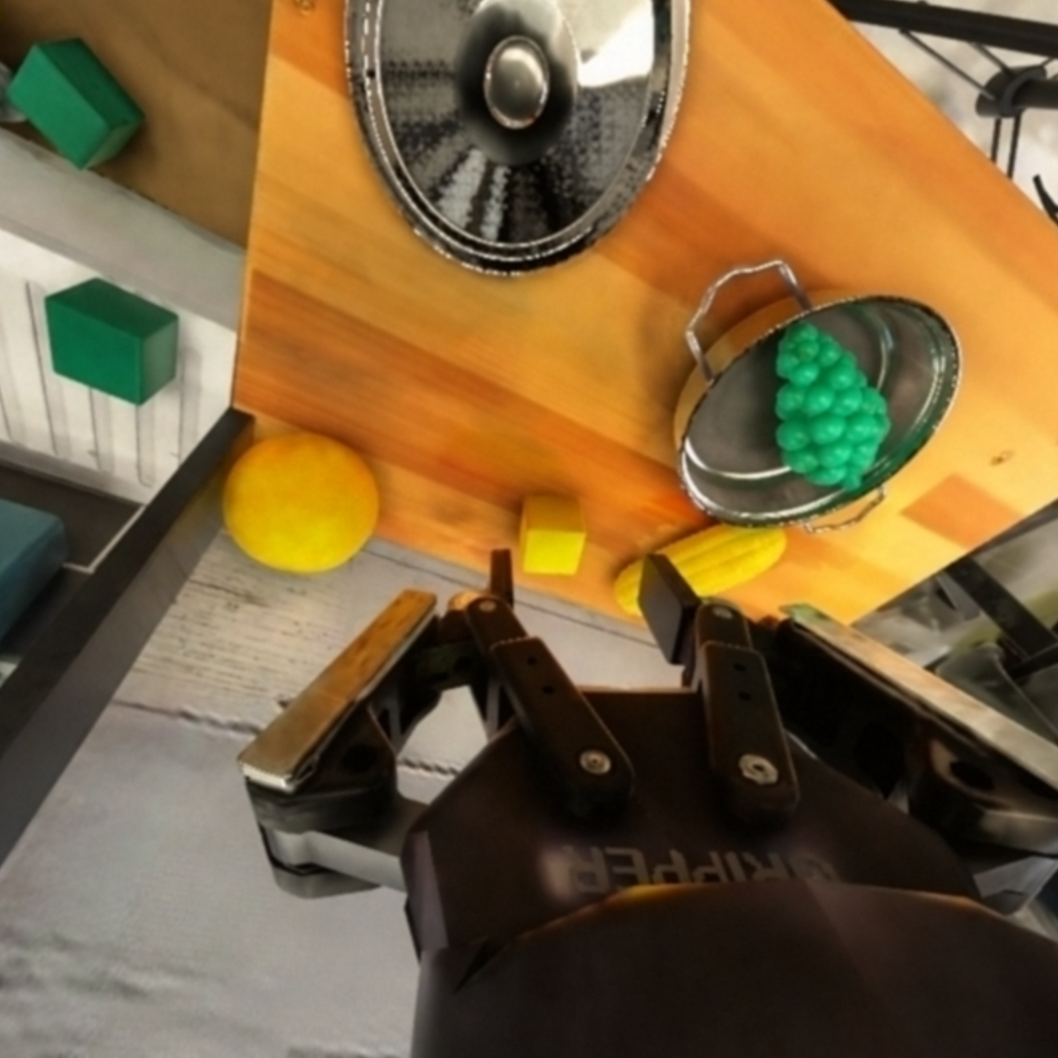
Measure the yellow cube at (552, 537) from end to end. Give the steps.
True size ~ 4.0 cm
Edges: (551, 572), (554, 496)
Apparent size = sqrt((554 - 551)**2 + (572 - 496)**2) = 76 px
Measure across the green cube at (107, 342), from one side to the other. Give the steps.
True size ~ 4.0 cm
Edges: (90, 387), (128, 290)
Apparent size = sqrt((128 - 90)**2 + (387 - 290)**2) = 104 px
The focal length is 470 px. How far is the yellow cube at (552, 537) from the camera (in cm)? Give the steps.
Distance from the camera = focal length * true size / apparent size = 470 * 4.0 / 76 = 24.7 cm
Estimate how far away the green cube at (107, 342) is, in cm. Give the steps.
Distance from the camera = focal length * true size / apparent size = 470 * 4.0 / 104 = 18.1 cm
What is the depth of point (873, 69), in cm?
13.7
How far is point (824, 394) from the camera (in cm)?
17.7
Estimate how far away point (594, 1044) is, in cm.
3.4
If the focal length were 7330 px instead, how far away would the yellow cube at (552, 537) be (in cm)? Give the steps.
Distance from the camera = focal length * true size / apparent size = 7330 * 4.0 / 76 = 385.8 cm
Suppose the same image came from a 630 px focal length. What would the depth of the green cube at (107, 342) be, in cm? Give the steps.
Distance from the camera = focal length * true size / apparent size = 630 * 4.0 / 104 = 24.2 cm
